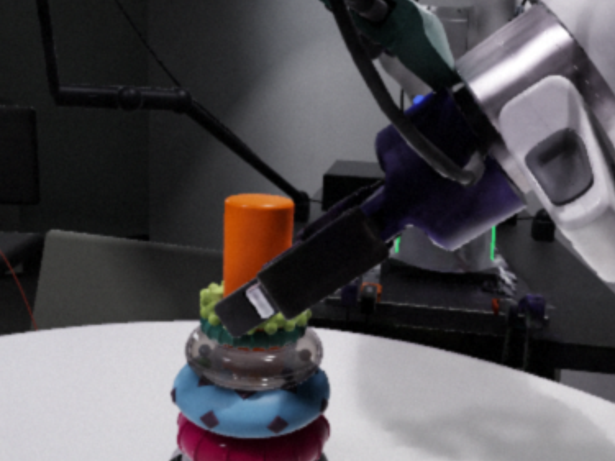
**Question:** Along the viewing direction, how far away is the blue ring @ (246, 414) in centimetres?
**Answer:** about 33.8 cm

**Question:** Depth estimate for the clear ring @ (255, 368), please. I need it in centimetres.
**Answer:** about 33.8 cm

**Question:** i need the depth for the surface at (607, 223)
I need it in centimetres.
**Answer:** about 23.6 cm

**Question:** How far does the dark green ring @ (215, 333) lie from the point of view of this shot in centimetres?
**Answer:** about 35.1 cm

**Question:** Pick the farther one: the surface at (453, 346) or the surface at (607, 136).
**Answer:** the surface at (453, 346)

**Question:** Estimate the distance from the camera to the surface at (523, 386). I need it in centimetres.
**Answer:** about 57.3 cm

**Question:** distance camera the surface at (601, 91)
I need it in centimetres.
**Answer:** about 25.6 cm

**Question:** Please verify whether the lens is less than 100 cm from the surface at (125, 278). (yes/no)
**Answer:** no

